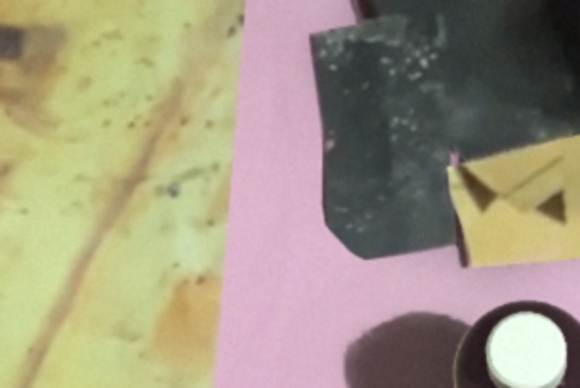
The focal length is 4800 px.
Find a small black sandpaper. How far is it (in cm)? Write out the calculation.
Pixel: (388, 88)
Opposite edges: (374, 21), (393, 255)
Size in pixels = √((393 − 374)² + (255 − 21)²) = 235 px
True size ≈ 6.2 cm
Distance from the camera = focal length × true size / size in pixels = 4800 × 6.2 / 235 = 126.6 cm
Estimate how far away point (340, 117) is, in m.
1.225
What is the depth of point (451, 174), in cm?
121.7
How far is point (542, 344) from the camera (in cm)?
113.4
